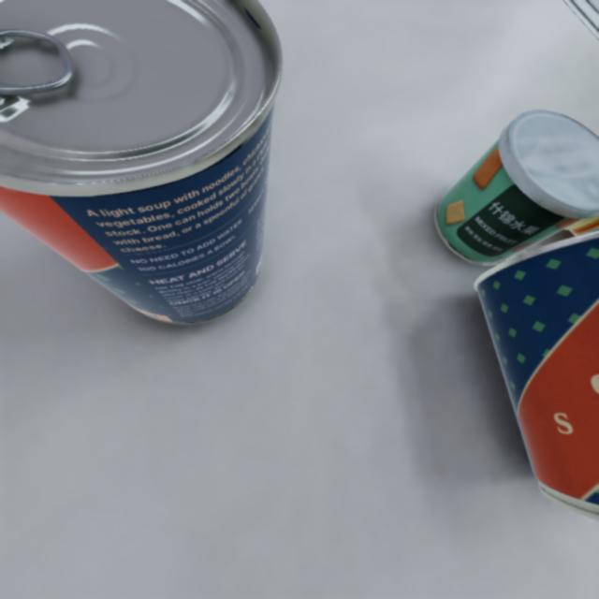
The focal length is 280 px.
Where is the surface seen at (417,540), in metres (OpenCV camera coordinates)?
(0.059, 0.120, 0.138)

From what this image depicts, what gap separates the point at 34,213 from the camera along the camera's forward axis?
59 millimetres

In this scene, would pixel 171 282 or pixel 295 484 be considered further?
pixel 295 484

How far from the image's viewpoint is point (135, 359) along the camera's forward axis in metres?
0.144

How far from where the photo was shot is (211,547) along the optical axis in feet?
0.409

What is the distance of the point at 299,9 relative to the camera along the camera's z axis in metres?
0.261

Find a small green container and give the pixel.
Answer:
(510, 220)

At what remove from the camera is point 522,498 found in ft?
0.501

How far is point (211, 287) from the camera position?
11.5cm

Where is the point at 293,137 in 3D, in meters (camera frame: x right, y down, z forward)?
(-0.005, -0.122, 0.210)

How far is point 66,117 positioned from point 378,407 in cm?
16.8

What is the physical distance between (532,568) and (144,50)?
0.266 metres

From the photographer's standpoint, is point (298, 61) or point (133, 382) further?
point (298, 61)

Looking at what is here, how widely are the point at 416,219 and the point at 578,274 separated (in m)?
0.103

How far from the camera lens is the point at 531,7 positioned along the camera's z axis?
0.334 metres

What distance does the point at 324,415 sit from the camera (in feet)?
0.493

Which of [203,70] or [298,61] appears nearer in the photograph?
[203,70]

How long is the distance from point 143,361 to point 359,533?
13.7 cm
